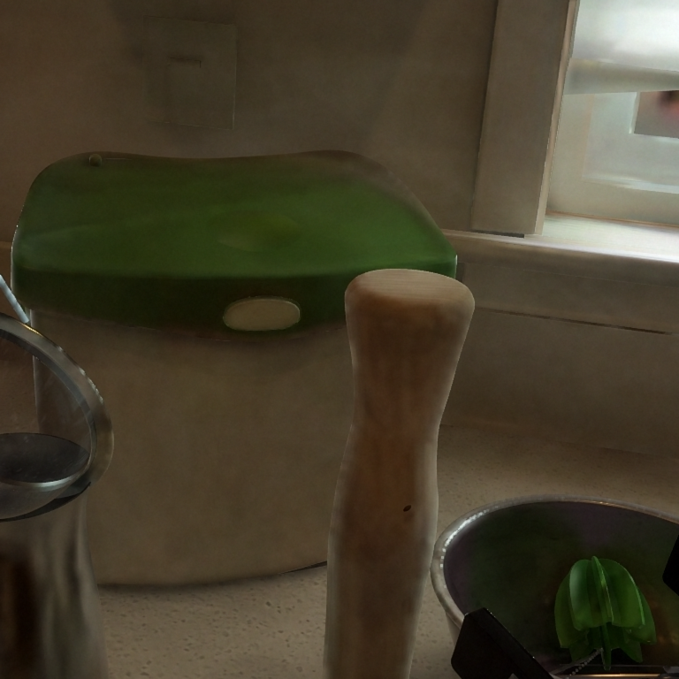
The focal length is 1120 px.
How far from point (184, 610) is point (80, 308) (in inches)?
8.01

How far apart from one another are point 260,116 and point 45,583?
1.730 feet

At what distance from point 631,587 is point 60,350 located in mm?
365

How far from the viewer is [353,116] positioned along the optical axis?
0.900 metres

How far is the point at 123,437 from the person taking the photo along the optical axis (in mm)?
643

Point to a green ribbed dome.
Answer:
(606, 619)

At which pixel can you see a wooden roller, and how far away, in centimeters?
[363,543], 40.0 centimeters

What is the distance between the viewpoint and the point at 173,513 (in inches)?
26.45

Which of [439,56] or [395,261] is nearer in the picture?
[395,261]

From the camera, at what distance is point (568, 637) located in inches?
25.11

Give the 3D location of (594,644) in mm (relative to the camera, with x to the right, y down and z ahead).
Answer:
(148, 176, 648)

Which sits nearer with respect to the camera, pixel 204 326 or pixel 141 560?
pixel 204 326

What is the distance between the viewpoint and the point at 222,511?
2.231 feet

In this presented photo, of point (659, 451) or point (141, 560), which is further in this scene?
point (659, 451)

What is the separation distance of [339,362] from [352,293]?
11.18 inches

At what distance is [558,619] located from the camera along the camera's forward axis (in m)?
0.648

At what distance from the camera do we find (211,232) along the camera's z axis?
2.149ft

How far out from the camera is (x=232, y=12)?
889mm

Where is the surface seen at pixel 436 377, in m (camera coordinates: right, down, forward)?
(0.033, 0.013, 0.381)
